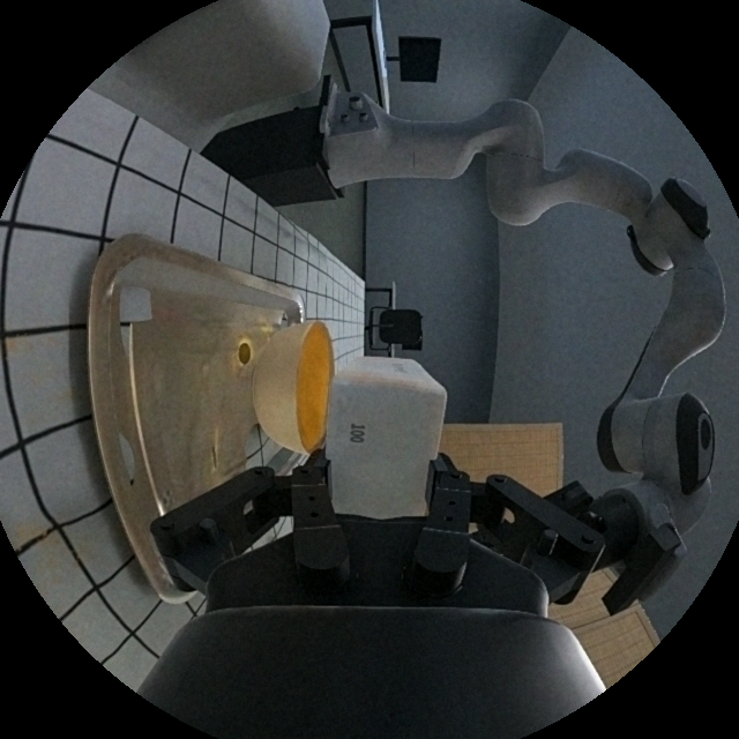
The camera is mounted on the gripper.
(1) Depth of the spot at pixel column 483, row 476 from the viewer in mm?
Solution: 1142
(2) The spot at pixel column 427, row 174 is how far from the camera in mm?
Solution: 381
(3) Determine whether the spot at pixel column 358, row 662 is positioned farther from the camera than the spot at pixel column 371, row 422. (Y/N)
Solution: N
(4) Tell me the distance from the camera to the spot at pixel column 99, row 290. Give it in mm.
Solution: 64
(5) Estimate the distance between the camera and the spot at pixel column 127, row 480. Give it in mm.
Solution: 77
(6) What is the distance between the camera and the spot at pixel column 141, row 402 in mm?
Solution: 104
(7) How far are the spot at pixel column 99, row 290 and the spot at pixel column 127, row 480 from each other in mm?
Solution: 78
